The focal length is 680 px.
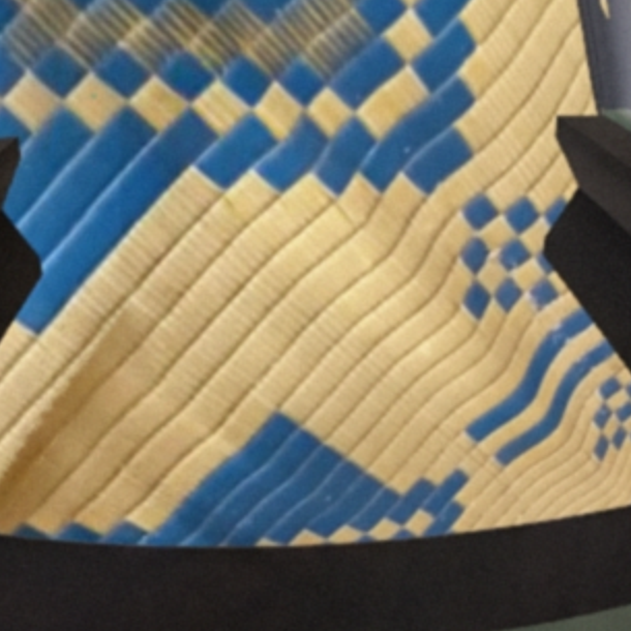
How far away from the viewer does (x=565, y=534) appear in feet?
0.09

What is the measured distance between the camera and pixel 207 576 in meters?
0.03

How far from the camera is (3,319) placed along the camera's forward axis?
8.0 centimetres

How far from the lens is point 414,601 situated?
0.079 feet

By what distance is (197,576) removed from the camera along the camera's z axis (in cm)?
2.5

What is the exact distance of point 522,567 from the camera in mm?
25

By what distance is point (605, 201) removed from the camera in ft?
0.27

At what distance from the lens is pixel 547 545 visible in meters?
0.03

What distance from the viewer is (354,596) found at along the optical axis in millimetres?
24
